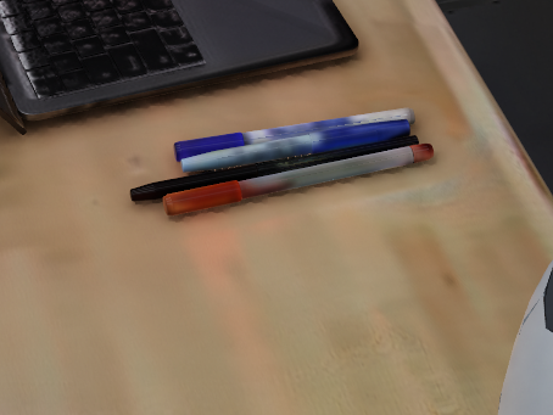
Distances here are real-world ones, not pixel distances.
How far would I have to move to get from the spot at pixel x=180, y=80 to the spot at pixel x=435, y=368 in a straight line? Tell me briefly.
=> They're about 0.266 m apart.
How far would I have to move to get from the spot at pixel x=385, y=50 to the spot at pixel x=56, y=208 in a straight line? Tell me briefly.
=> They're about 0.239 m apart.
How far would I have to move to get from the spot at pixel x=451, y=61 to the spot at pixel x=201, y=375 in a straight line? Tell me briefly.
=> They're about 0.302 m apart.
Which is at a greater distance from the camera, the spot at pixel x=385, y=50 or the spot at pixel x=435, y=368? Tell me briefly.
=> It's the spot at pixel x=385, y=50.
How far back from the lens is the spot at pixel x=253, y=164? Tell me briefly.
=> 1.063 m from the camera.
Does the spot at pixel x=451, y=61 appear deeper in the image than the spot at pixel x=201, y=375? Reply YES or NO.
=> YES
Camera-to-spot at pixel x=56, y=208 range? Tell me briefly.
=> Close to 1.052 m.
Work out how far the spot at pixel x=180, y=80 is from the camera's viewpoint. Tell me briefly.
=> Its depth is about 1.121 m.
